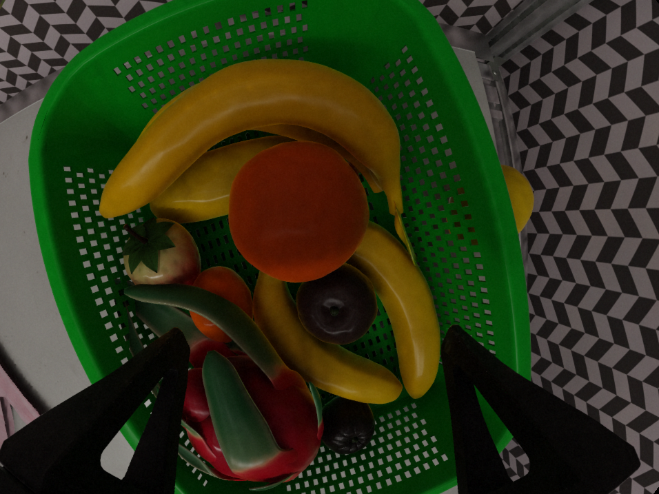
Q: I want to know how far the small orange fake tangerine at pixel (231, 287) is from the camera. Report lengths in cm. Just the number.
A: 17.1
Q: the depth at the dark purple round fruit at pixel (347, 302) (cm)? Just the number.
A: 16.5
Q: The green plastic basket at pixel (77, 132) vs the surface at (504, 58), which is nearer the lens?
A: green plastic basket at pixel (77, 132)
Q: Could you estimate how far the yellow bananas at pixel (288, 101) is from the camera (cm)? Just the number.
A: 11.6
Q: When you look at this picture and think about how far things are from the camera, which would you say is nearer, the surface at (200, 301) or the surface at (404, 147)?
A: surface at (200, 301)
